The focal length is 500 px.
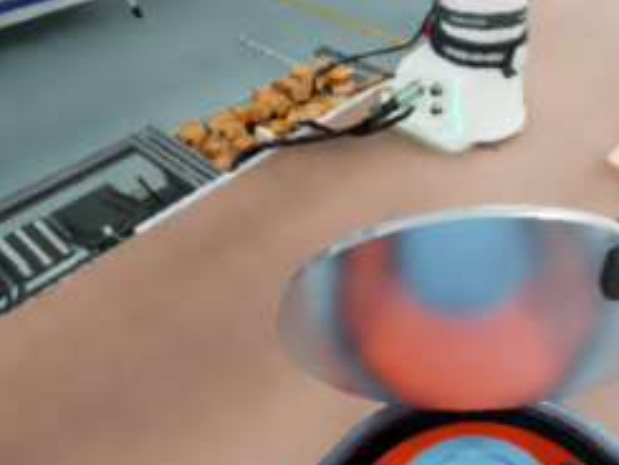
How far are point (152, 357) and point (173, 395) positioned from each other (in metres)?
0.051

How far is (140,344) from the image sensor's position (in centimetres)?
55.6

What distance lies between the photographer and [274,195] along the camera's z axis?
0.674m

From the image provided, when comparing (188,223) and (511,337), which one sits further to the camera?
(188,223)

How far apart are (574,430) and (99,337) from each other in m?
0.480

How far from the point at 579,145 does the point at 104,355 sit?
2.026ft

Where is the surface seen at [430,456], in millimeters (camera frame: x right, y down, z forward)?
(44, 78, 174)

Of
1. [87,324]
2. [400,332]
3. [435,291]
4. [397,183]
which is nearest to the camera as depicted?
[435,291]

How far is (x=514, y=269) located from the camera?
0.135 metres

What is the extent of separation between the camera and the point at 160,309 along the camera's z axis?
58.2 cm

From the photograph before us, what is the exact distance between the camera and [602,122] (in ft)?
2.154

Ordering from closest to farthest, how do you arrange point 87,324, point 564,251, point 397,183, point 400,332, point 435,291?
point 564,251 < point 435,291 < point 400,332 < point 87,324 < point 397,183

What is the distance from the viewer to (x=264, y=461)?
1.464 feet

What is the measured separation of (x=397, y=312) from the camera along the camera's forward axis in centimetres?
16.3

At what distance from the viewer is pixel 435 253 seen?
135mm

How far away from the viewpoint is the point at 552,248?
12.5 centimetres

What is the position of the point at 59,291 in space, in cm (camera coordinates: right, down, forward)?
(-25.1, 6.0, 62.8)

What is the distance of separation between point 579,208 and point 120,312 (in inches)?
20.73

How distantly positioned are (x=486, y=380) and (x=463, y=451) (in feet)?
0.123

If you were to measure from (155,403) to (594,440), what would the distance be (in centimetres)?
39.9

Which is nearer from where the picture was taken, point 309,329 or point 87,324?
point 309,329

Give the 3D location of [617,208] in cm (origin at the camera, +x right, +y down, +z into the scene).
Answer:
(37.8, -2.8, 54.1)

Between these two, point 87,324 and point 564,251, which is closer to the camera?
point 564,251
